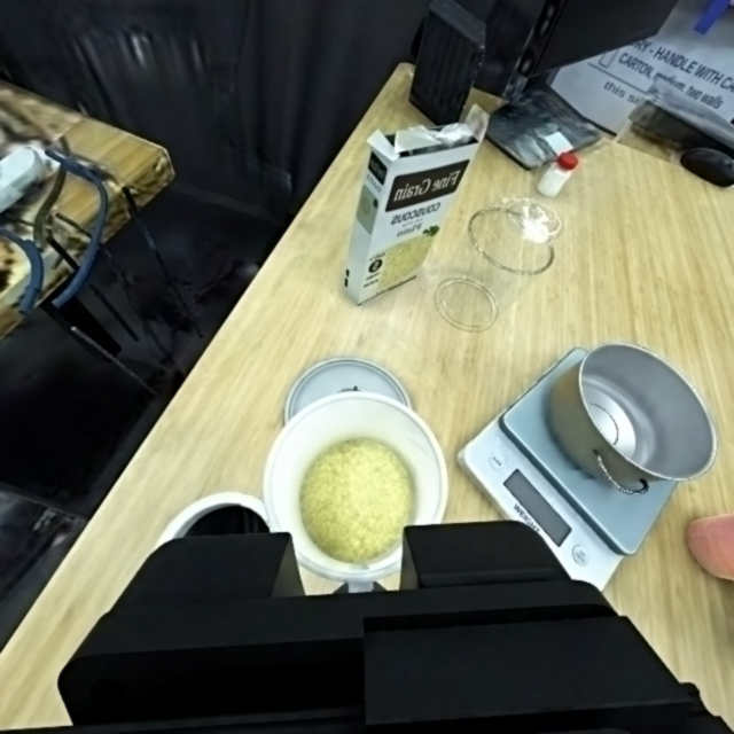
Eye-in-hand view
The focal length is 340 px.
The grey pot near 601,421 lies at roughly 12.9 in from the camera.
Of the two, the yellow grains near 343,521 and the black computer monitor near 603,23, the one nearest the camera is the yellow grains.
The spot at pixel 724,348 has a depth from the camera of 18.0 in.
